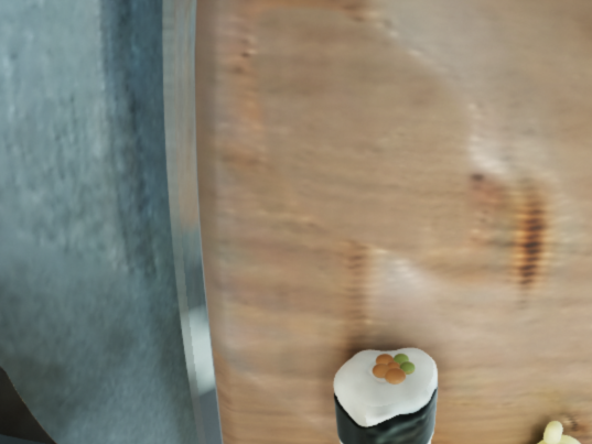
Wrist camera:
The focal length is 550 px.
What is the distance between the camera and the spot at pixel (x=8, y=226)?
=> About 12 cm from the camera.
the camera and the spot at pixel (x=535, y=64) more than 20 cm apart? Return a boolean.
=> false
I'm trying to tell which is farther from the camera, the spot at pixel (x=488, y=9) or the spot at pixel (x=461, y=161).
=> Looks like the spot at pixel (x=461, y=161).
The spot at pixel (x=502, y=134) and the spot at pixel (x=315, y=288): which is further from the camera?
=> Farther: the spot at pixel (x=315, y=288)
What's the camera's distance to the spot at pixel (x=551, y=159)?
=> That's 14 cm.
What's the length of the vector from the spot at pixel (x=315, y=288) to the spot at pixel (x=8, y=226)?
=> They're about 9 cm apart.
